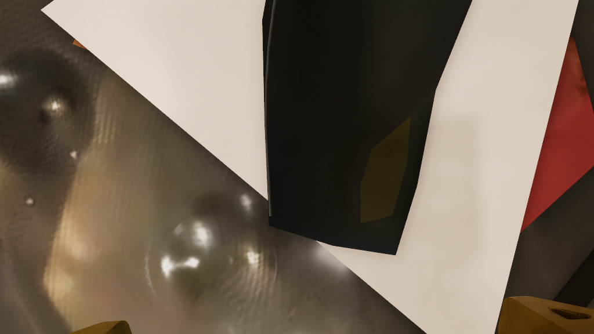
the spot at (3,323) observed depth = 0.199 m
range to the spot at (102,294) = 0.194 m
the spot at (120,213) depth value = 0.191 m
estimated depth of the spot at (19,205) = 0.194 m
